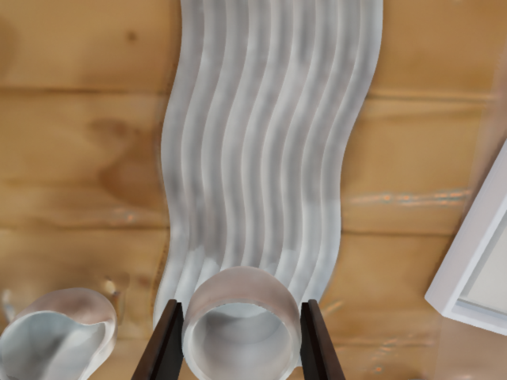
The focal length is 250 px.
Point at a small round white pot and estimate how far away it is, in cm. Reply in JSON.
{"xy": [264, 344], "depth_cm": 13.9}
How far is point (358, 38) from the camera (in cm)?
14.7
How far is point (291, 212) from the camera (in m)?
0.172
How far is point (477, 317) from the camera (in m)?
0.174
